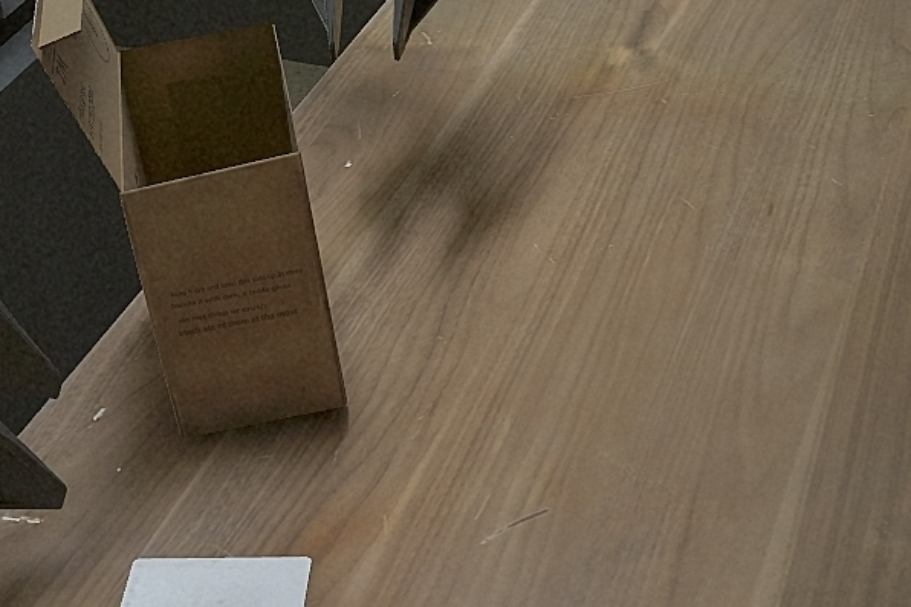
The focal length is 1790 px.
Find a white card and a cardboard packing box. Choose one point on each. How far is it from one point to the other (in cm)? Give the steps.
White card: at (277, 590), depth ~ 82.2 cm
Cardboard packing box: at (246, 234), depth ~ 86.1 cm
Offset in the image plane ~ 16.6 cm
Depth offset = 86.1 - 82.2 = 3.9 cm
Straight-line distance = sqrt(offset in the image plane**2 + depth offset**2) = sqrt(16.6**2 + 3.9**2) = 17.1 cm
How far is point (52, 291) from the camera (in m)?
1.391
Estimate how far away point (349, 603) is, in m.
0.813
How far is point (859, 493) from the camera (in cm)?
83.6
